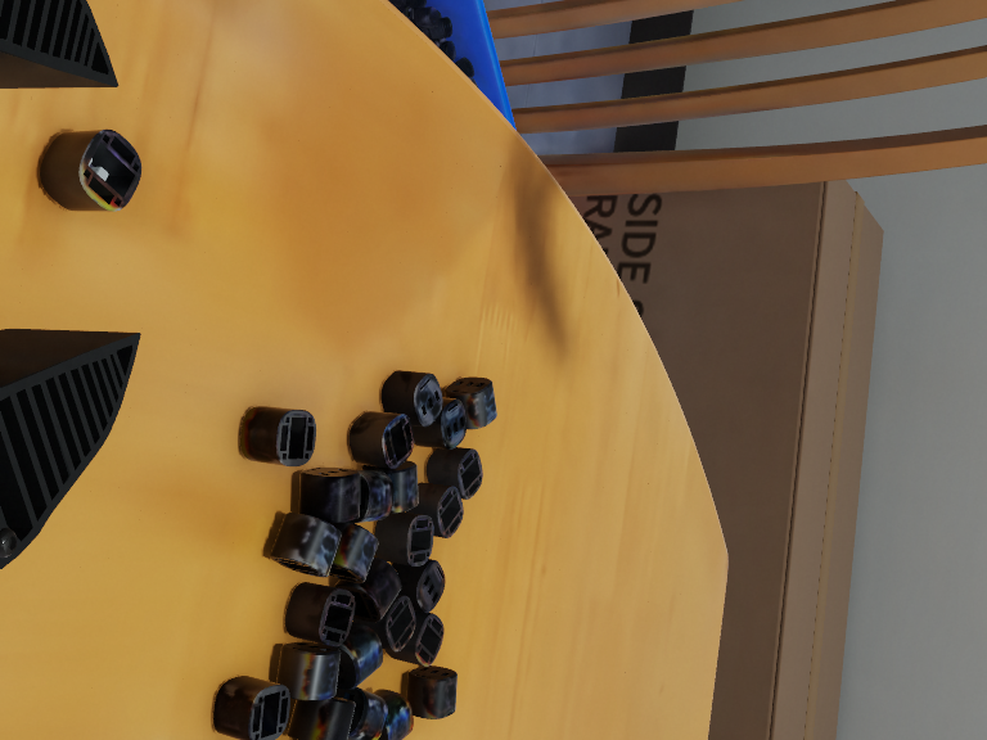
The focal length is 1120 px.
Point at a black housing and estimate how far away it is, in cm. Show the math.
Location: (330, 614)
Endpoints: (287, 605), (351, 621)
Apparent size = √((351 - 287)² + (621 - 605)²) = 66 px
True size ≈ 1.9 cm
Distance from the camera = focal length · true size / apparent size = 1120 · 1.9 / 66 = 32.2 cm
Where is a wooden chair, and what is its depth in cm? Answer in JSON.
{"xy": [783, 163], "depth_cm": 99.7}
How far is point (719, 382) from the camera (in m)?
1.591
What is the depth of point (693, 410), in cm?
160.3
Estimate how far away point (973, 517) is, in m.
1.846
